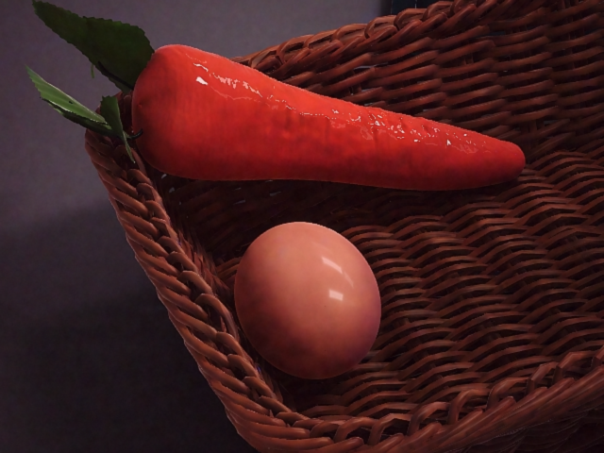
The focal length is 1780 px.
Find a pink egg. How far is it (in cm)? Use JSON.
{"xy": [310, 269], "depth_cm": 52.4}
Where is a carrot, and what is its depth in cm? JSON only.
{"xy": [232, 119], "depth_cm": 55.5}
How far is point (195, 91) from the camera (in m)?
0.55
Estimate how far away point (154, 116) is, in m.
0.55
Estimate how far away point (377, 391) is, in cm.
54.7
